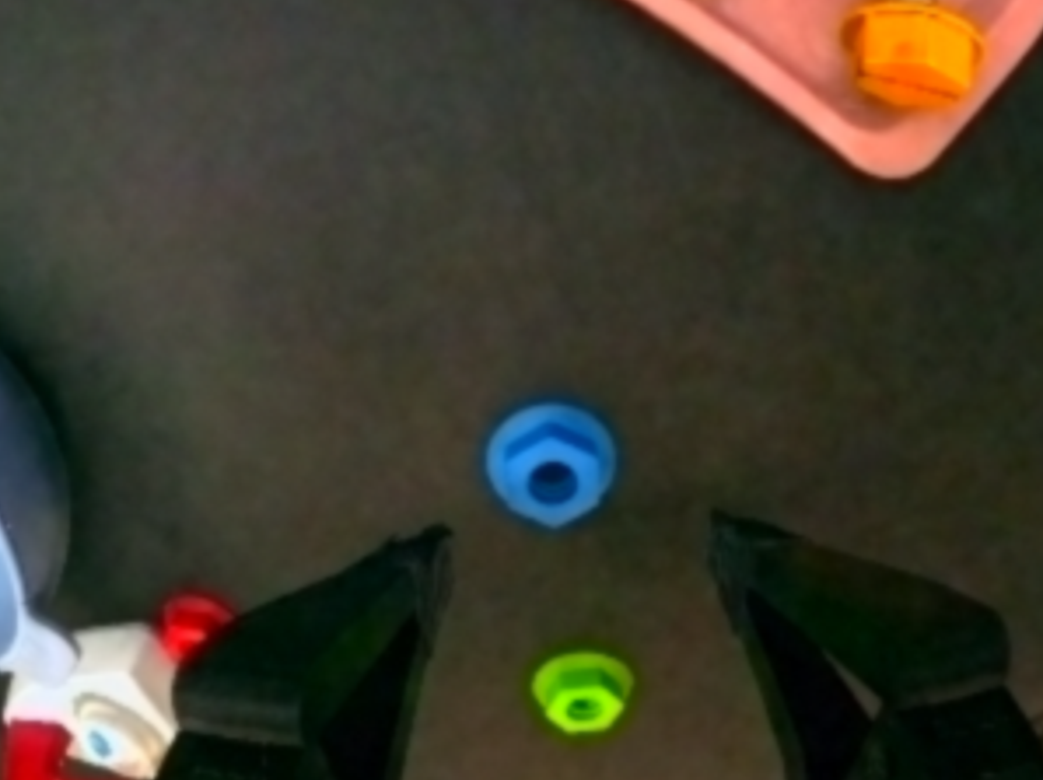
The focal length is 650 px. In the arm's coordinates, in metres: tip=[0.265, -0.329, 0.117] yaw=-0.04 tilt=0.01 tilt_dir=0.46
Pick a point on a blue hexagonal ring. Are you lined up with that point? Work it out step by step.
Blue hexagonal ring: pixel (589, 445)
Spot straight below the gripper: (574, 479)
Gap right in the image ≈ 0.005 m
Gap up in the image ≈ 0.009 m
Image right, in the arm's axes = (cos(yaw), sin(yaw)) = (cos(-0.04), sin(-0.04)) = (0.999, -0.040)
Image up, in the arm's axes = (-sin(yaw), cos(yaw)) = (0.040, 0.999)
Move = gap right * image right + gap up * image up = 0.005 * (0.999, -0.040) + 0.009 * (0.040, 0.999) = (0.005, 0.009) m
Target = tip + move = (0.265, -0.329) + (0.005, 0.009) = (0.270, -0.320) m
Distance to move = sqrt(0.005^2 + 0.009^2) = 0.010 m
Lined up (within 0.02 m)? 0.010 < 0.02, so yes
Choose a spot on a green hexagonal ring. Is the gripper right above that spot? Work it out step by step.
Green hexagonal ring: pixel (568, 680)
Spot straight below the gripper: (574, 479)
Gap right in the image ≈ -0.003 m
Gap up in the image ≈ -0.079 m
Image right, in the arm's axes = (cos(yaw), sin(yaw)) = (cos(-0.04), sin(-0.04)) = (0.999, -0.040)
Image up, in the arm's axes = (-sin(yaw), cos(yaw)) = (0.040, 0.999)
Move = gap right * image right + gap up * image up = -0.003 * (0.999, -0.040) + (-0.079) * (0.040, 0.999) = (-0.006, -0.079) m
Target = tip + move = (0.265, -0.329) + (-0.006, -0.079) = (0.259, -0.408) m
Distance to move = sqrt((-0.006)^2 + (-0.079)^2) = 0.079 m
Lined up (within 0.02 m)? 0.079 >= 0.02, so no
